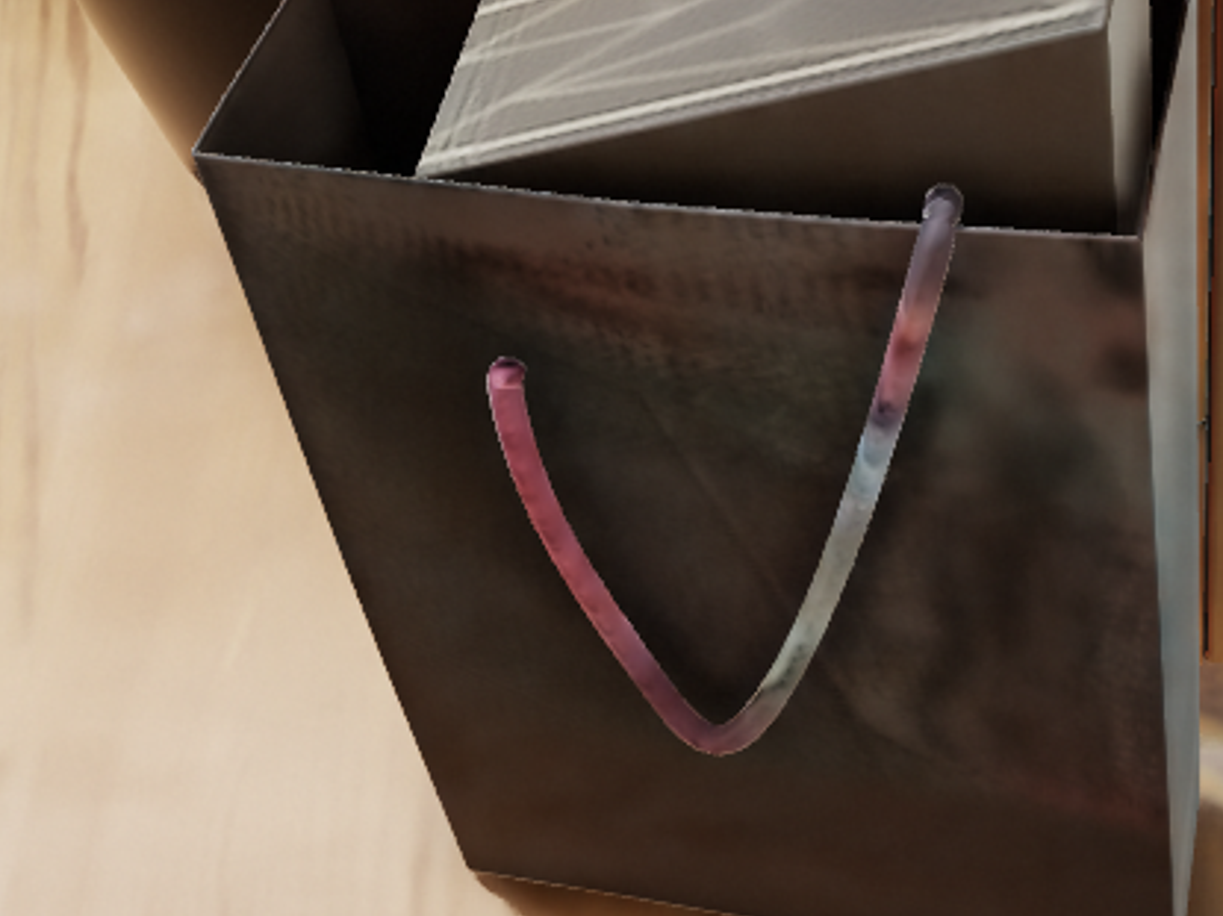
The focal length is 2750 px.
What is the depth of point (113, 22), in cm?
67.5
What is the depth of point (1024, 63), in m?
0.38
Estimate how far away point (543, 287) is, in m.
0.43
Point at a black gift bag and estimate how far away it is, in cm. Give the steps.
Pixel: (882, 675)
Endpoints: (309, 469), (1198, 469)
Apparent size = 1198 - 309 = 889 px
Physical size ≈ 15.4 cm
Depth = focal length * physical size / apparent size = 2750 * 15.4 / 889 = 47.6 cm
